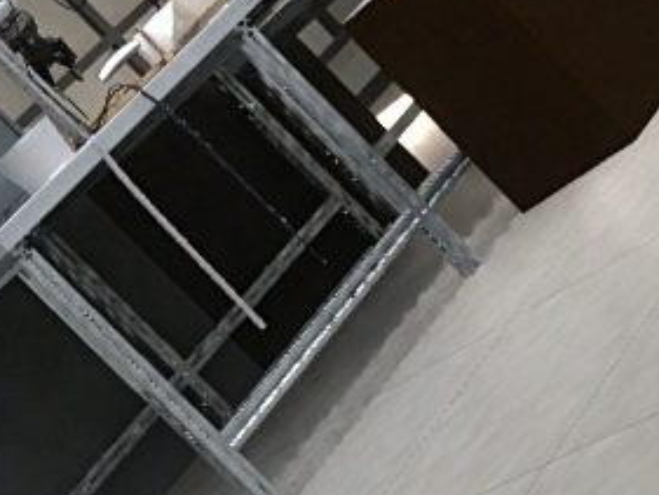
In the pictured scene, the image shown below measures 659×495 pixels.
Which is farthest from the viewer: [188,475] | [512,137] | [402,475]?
[188,475]

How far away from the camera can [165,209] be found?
5340 millimetres

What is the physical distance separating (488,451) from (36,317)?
7.259 feet

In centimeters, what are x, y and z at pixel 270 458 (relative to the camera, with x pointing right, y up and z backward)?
(-12.5, -45.0, -432.6)

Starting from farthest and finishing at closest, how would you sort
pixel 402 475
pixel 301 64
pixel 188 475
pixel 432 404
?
1. pixel 301 64
2. pixel 188 475
3. pixel 432 404
4. pixel 402 475

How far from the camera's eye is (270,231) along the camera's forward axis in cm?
548.1

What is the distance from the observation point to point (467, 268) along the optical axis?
4.178 m

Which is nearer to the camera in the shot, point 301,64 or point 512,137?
point 512,137

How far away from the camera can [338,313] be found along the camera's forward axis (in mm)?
3990

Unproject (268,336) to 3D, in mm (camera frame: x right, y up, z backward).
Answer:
(-161, -236, -5360)

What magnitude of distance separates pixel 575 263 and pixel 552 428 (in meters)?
0.720

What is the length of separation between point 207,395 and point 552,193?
1306mm

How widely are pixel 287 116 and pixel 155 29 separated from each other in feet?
3.679

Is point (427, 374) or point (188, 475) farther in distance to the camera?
point (188, 475)

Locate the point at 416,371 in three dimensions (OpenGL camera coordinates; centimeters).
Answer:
(16.6, -23.7, -387.1)

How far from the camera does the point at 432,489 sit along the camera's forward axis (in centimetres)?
311.4

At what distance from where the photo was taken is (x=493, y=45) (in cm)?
399.4

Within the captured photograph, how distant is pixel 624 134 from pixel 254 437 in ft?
4.057

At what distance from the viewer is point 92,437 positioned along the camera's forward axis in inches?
196.04

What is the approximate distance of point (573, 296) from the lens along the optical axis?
11.062ft

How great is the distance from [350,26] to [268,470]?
0.941m

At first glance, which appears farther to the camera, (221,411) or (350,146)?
(221,411)

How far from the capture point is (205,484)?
15.431ft
